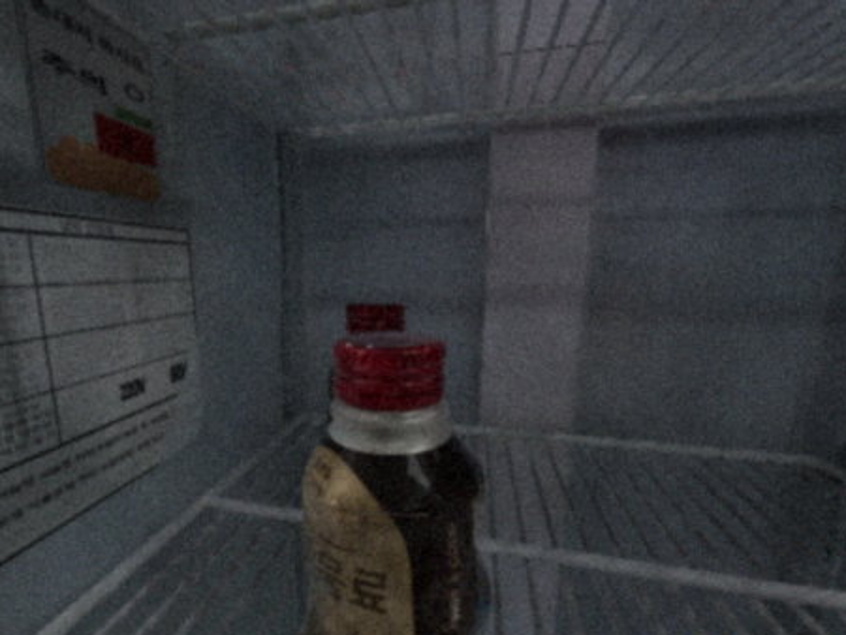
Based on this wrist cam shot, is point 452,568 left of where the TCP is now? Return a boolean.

False

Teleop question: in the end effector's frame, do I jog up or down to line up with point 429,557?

In the gripper's frame, pointing straight at point 429,557 requires the gripper to move down.

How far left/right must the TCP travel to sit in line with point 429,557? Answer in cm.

In the left-right direction, point 429,557 is displaced from the claw by 0.7 centimetres right.

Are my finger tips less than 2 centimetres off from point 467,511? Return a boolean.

False

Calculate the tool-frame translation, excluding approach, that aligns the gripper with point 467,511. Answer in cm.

The alignment correction needed for point 467,511 in the gripper frame is 1.9 centimetres right and 1.2 centimetres down.

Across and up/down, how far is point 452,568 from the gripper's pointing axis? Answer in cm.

The in-plane displacement from the gripper axis to point 452,568 amounts to 1.4 centimetres right and 2.6 centimetres down.

